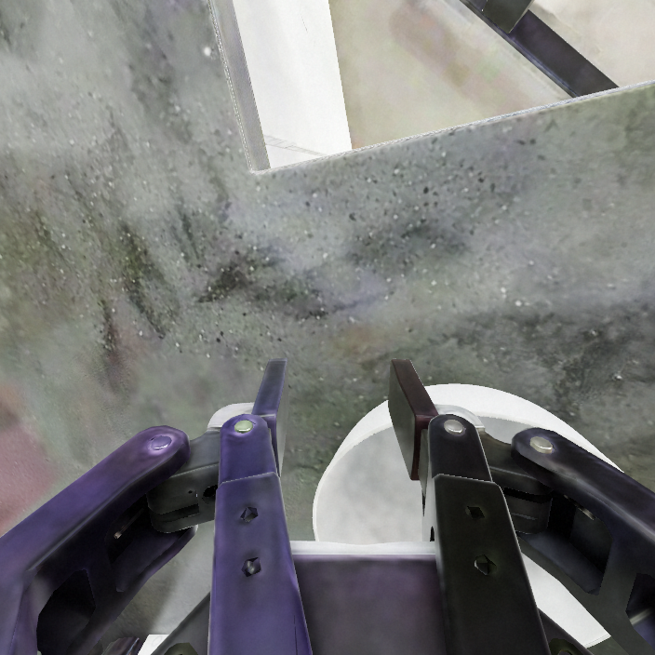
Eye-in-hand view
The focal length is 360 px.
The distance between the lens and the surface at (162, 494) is 3.3 inches.
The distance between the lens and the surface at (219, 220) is 9.1 inches.
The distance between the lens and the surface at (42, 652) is 2.6 inches.
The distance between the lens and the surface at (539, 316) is 8.5 inches.
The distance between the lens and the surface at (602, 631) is 8.4 inches.
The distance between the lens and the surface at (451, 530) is 2.4 inches.
